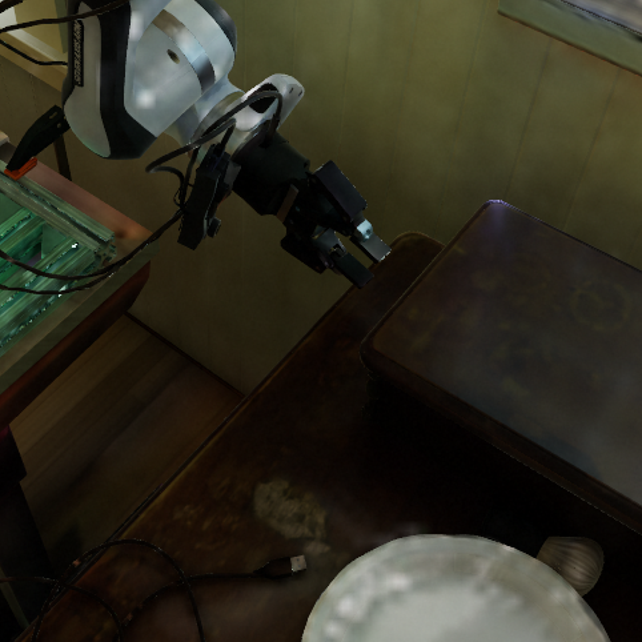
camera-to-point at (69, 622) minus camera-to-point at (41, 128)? -304 millimeters
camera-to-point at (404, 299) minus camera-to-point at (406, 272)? -175 millimeters
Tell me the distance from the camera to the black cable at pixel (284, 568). 906 millimeters
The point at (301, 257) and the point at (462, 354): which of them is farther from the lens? the point at (301, 257)
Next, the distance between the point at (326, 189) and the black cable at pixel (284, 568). 359 millimeters
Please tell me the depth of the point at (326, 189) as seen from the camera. 996 millimeters
